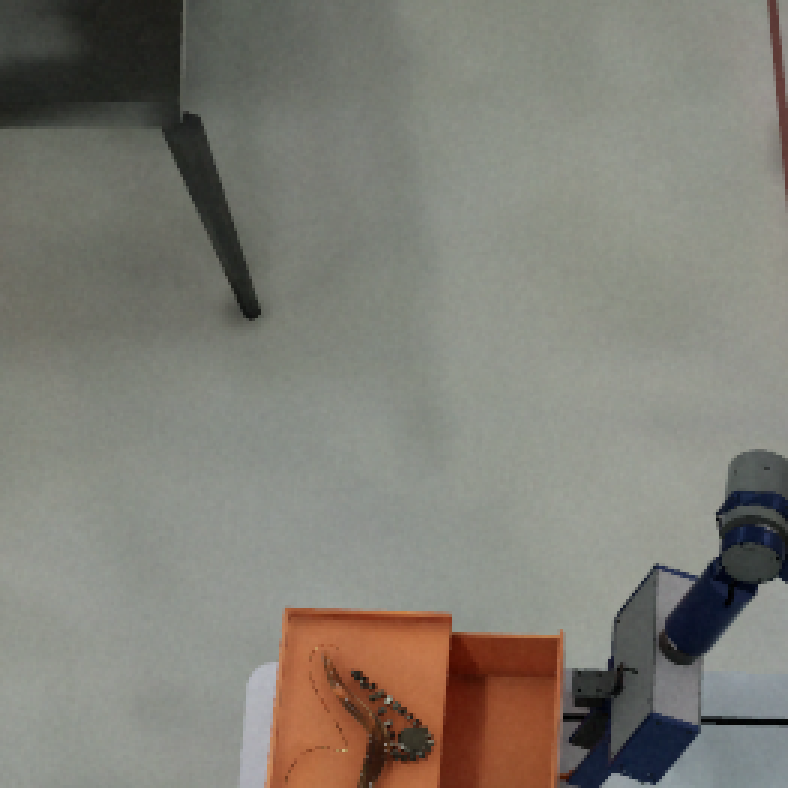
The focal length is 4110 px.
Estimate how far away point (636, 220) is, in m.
4.891
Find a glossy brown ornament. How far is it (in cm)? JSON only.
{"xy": [367, 714], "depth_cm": 338.7}
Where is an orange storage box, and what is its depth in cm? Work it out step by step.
Location: (474, 687)
Opposite edges: (266, 756), (559, 765)
Apparent span = √((559 − 266)² + (765 − 756)²) = 293 px
Real span ≈ 25.2 cm
Depth = focal length × real span ÷ apparent span = 4110 × 25.2 ÷ 293 = 353.5 cm
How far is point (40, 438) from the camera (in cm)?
467.1
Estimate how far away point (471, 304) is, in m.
4.807
